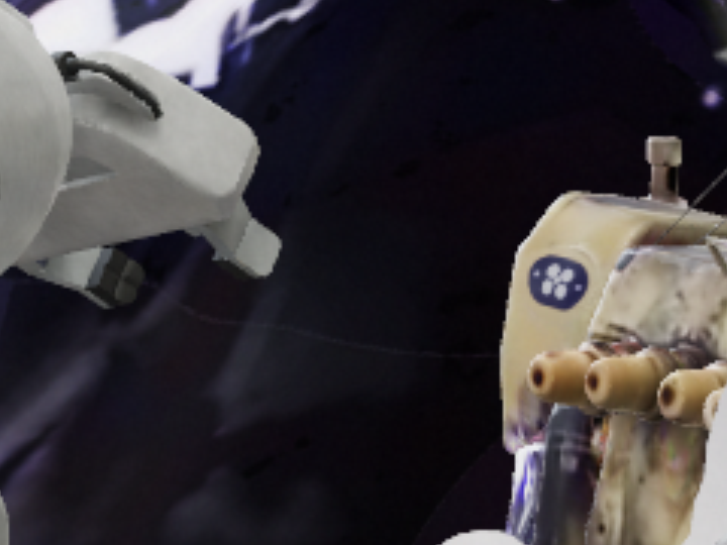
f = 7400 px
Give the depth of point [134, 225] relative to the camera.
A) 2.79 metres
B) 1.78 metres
A) 2.79 metres
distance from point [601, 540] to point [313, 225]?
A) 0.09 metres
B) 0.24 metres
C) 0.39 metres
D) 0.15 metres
C) 0.39 metres
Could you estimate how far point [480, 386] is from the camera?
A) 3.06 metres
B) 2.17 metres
A) 3.06 metres
